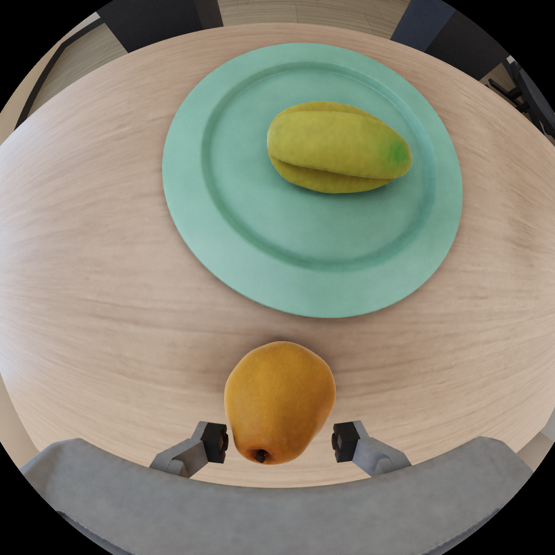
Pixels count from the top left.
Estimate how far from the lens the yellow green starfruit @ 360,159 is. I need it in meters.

0.092 m.

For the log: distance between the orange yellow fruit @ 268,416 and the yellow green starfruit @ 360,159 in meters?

0.128 m.

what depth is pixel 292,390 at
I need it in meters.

0.101 m.

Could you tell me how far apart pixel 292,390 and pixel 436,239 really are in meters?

0.147 m.

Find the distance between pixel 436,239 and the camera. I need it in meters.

0.138 m.

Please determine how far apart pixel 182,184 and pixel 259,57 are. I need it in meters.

0.136 m.

